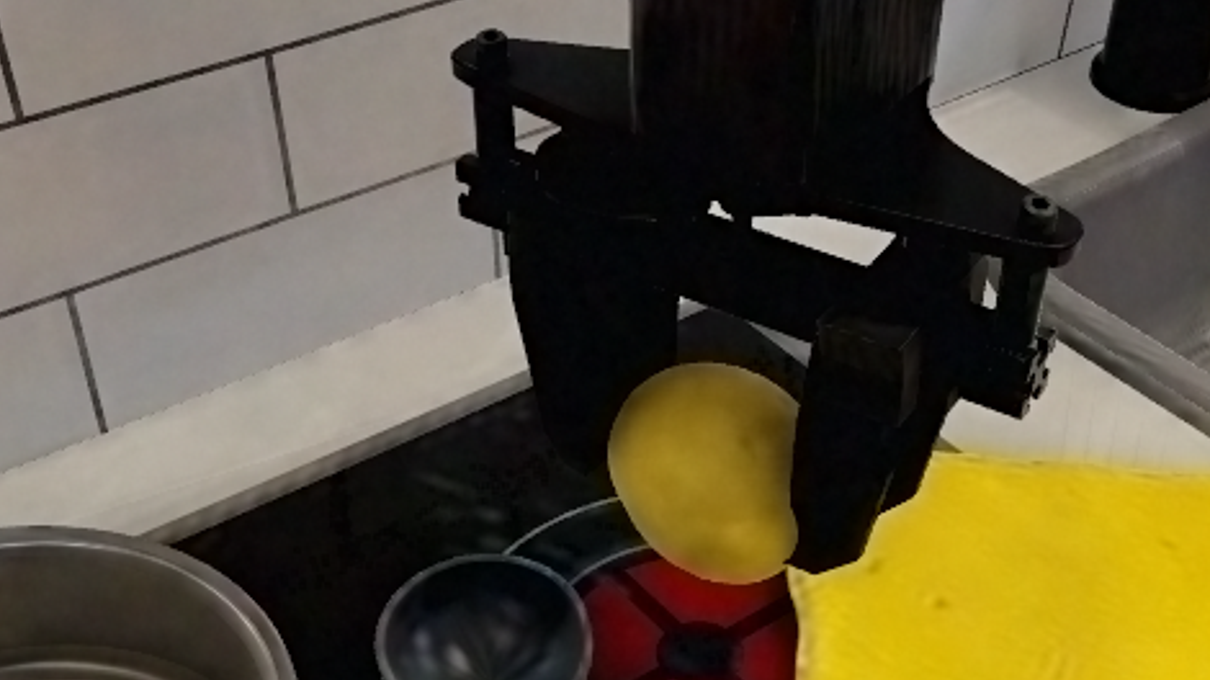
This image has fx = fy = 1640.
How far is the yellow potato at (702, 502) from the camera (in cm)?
26.6
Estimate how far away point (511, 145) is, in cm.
26.3
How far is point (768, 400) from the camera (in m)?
0.26
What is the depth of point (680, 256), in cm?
24.9
